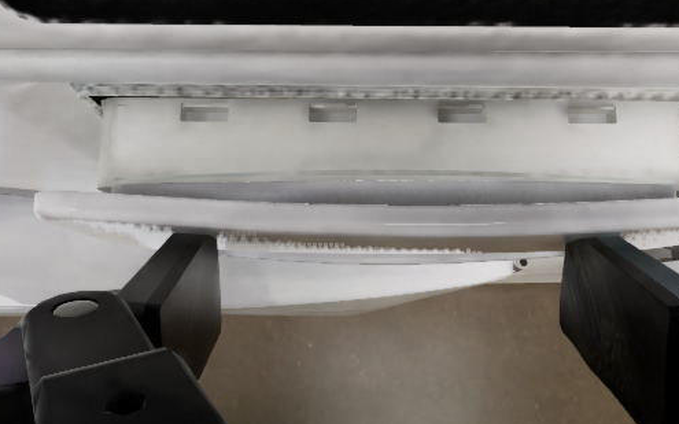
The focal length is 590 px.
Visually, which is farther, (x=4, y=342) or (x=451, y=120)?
(x=451, y=120)

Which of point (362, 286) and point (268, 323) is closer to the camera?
point (362, 286)

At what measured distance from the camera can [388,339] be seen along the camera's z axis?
3.094 feet

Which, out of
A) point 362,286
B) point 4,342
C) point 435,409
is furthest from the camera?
point 435,409

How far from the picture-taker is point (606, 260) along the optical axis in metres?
0.096

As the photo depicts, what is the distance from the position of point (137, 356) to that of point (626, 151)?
0.100 metres

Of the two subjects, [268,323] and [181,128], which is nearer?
[181,128]

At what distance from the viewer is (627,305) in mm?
90

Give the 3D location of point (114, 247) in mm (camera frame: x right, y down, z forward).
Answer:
(-78, 12, 203)

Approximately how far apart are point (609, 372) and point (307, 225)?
5.5 cm

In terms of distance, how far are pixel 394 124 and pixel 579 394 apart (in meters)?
0.943

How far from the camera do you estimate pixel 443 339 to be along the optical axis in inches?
37.12

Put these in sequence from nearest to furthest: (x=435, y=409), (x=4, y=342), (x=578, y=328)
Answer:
(x=4, y=342), (x=578, y=328), (x=435, y=409)

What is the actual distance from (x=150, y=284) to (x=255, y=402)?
89.9cm

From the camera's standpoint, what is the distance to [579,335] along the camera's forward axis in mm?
107

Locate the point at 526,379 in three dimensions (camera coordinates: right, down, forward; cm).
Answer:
(29.6, 26.5, 93.3)

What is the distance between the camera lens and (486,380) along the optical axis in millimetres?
932

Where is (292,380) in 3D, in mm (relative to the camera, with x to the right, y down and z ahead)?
(-74, 268, 933)

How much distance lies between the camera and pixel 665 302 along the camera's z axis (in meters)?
0.079

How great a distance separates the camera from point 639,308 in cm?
8.6

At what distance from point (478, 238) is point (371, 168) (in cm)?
2.6

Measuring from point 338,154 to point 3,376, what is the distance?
0.069 m

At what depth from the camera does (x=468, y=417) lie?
923 mm
